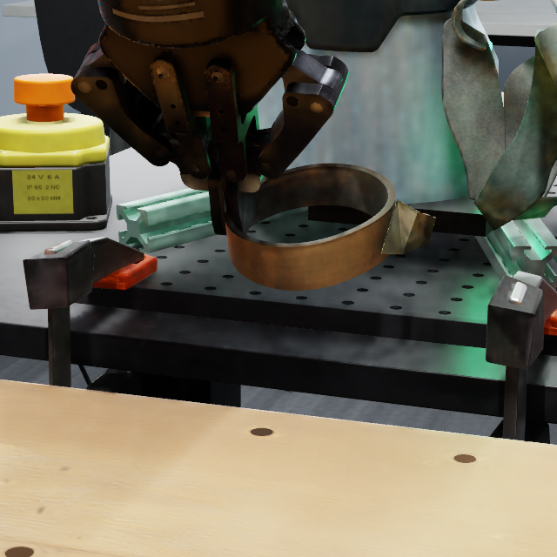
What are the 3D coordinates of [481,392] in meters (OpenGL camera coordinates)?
(0.094, -0.053, -0.701)

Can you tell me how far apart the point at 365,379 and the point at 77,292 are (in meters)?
0.148

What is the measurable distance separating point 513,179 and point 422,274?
0.090 metres

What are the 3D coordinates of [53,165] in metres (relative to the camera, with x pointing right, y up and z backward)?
(-0.143, 0.072, -0.963)

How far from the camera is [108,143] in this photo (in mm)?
1010

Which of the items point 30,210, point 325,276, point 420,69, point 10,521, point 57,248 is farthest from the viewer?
point 30,210

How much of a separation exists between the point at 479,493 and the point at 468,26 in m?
0.376

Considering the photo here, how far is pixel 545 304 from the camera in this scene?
0.711 m

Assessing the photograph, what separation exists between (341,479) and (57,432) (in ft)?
0.388

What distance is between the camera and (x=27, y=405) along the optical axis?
0.619 meters

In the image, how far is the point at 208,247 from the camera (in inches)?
34.81

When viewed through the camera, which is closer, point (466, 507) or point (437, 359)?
point (466, 507)

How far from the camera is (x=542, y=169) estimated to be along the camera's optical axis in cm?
75.9

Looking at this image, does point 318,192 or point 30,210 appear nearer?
point 318,192

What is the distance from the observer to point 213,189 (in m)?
0.707

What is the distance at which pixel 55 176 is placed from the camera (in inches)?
37.92

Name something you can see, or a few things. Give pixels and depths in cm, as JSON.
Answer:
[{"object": "tape roll", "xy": [402, 237], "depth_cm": 70.1}]

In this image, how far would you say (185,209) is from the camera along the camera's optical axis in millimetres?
889
